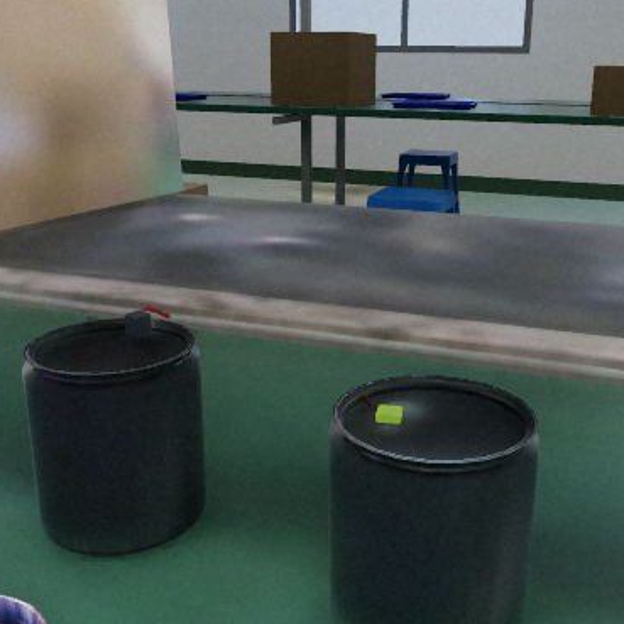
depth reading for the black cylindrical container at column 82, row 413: 289 mm
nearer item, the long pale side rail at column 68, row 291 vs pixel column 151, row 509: Pixel column 151, row 509
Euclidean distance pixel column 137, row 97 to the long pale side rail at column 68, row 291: 475 mm
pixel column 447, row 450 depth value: 236 mm
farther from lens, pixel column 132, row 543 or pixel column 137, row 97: Pixel column 137, row 97
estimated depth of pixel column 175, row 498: 311 mm
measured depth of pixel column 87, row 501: 299 mm
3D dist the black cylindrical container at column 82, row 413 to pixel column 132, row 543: 56 mm
